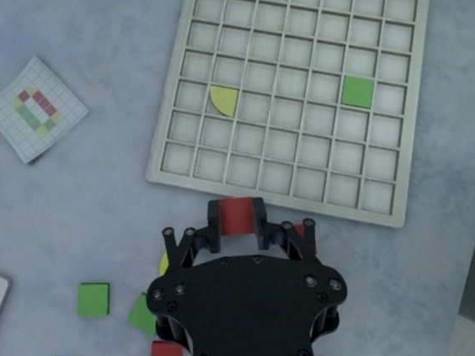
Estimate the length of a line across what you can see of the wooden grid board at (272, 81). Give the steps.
Physical size ≈ 22.4 cm
Edges: (170, 62), (416, 109)
Size in pixels = √((416 − 170)² + (109 − 62)²) = 250 px
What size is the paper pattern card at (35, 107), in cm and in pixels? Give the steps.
Physical size ≈ 7.2 cm
Edges: (5, 136), (62, 82)
Size in pixels = √((62 − 5)² + (136 − 82)²) = 79 px
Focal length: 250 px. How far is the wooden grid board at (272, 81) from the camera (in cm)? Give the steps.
Distance = focal length × physical size ÷ size in pixels = 250 × 22.4 ÷ 250 = 22.4 cm
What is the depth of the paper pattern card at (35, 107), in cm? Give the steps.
Distance = focal length × physical size ÷ size in pixels = 250 × 7.2 ÷ 79 = 22.8 cm
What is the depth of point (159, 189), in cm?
22.2
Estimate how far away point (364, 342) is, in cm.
20.6
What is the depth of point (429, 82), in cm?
22.6
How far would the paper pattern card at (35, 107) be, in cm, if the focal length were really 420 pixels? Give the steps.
Distance = focal length × physical size ÷ size in pixels = 420 × 7.2 ÷ 79 = 38.3 cm
